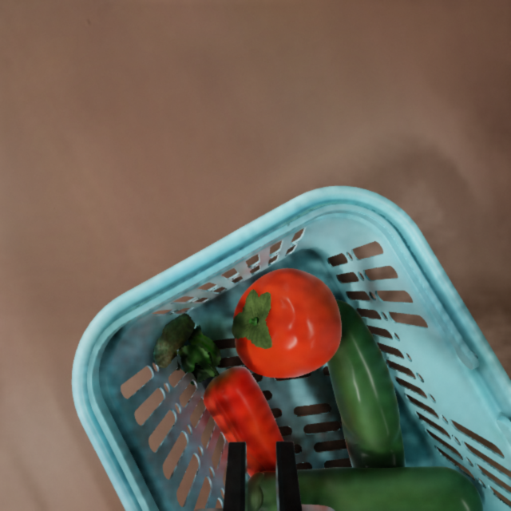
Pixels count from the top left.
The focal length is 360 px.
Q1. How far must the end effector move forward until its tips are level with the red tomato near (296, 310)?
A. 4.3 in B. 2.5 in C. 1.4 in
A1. A

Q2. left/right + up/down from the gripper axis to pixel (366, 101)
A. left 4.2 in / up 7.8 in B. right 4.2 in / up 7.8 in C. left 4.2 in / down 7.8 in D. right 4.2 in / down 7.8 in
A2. B

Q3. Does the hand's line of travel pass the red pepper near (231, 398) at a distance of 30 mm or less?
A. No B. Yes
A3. A

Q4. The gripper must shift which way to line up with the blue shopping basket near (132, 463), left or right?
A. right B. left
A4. B

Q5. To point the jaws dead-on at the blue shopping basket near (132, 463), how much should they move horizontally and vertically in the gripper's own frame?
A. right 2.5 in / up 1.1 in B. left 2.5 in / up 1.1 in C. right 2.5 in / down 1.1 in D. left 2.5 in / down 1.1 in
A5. D

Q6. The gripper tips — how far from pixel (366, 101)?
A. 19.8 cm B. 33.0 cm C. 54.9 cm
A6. B

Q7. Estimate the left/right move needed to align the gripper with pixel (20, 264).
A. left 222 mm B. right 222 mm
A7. A

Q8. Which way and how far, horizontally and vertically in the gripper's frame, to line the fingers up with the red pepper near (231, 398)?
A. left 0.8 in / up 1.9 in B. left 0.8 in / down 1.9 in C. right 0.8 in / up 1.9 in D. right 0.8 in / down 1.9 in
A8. B

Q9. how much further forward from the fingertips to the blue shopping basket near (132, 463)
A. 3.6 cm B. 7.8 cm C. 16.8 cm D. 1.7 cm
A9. A

